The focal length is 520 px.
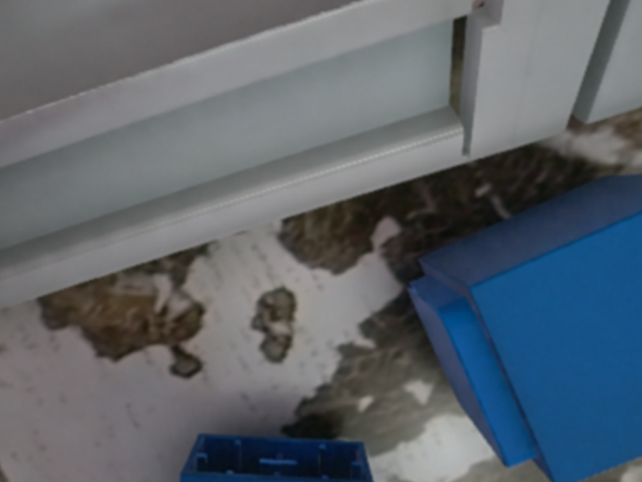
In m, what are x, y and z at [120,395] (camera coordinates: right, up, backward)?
(-0.041, -0.032, -0.104)

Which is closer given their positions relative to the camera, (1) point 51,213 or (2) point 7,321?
(1) point 51,213

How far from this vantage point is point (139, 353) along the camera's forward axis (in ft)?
0.340

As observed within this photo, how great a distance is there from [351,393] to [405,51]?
0.069 meters

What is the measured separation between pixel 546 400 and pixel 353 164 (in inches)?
1.66

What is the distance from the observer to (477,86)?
6.2 centimetres

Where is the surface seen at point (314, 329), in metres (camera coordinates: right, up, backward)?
(-0.002, -0.018, -0.104)

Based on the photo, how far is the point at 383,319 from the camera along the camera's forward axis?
0.105m

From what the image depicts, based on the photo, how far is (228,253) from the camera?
0.102 m

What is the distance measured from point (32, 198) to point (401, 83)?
0.049 metres

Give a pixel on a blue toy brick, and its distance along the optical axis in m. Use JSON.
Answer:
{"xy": [592, 356], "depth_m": 0.074}

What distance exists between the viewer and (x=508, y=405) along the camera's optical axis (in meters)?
0.077

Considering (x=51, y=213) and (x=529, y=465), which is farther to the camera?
(x=529, y=465)

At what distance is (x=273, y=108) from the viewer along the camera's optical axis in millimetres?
63

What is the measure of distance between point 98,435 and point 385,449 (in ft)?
0.194

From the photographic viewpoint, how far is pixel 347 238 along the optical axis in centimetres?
10.3

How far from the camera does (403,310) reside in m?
0.105

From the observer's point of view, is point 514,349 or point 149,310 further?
point 149,310
